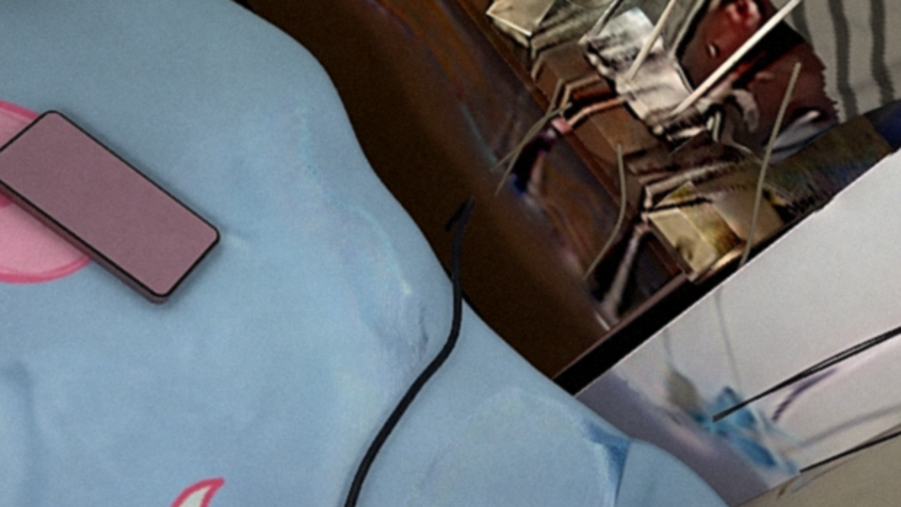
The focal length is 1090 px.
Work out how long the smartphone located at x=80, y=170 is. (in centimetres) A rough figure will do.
14
